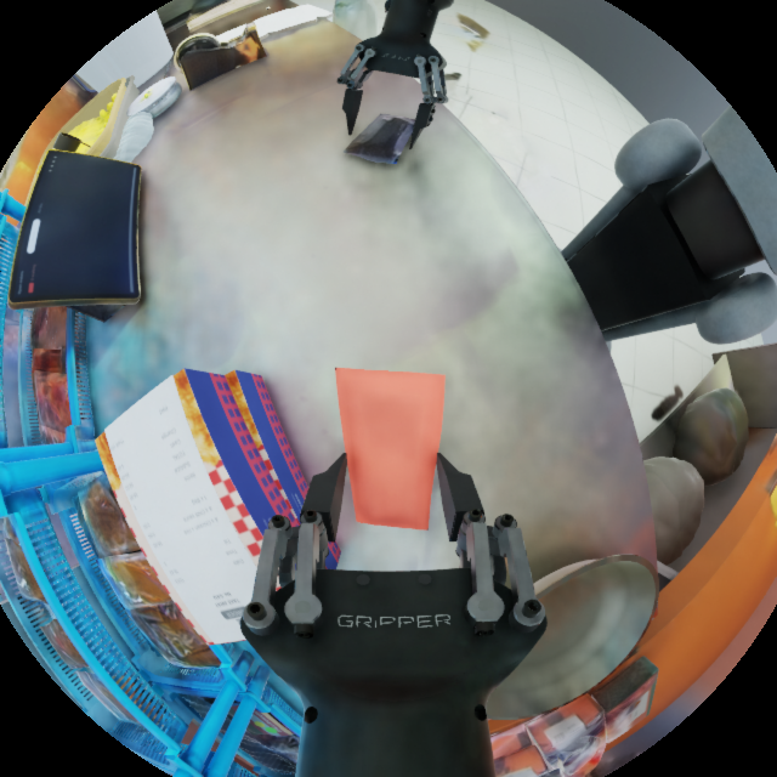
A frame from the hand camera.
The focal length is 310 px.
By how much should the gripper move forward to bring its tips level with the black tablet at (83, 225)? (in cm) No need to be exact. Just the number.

9

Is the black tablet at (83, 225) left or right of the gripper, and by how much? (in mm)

left: 359

